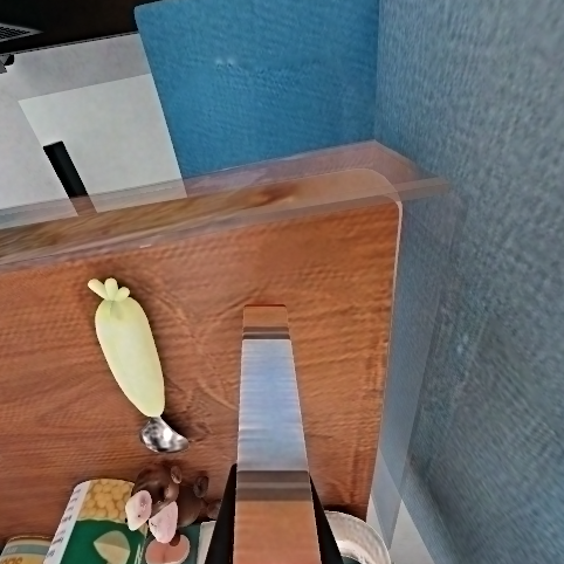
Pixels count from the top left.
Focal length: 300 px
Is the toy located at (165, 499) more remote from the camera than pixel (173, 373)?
Yep.
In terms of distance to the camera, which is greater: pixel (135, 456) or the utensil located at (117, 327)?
Pixel (135, 456).
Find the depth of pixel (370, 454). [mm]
Roughly 245 mm.
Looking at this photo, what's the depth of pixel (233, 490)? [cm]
Roughly 8.4 cm.
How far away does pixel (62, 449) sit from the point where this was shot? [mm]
Roughly 210 mm.
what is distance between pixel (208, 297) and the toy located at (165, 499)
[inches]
Roughly 6.7 in.
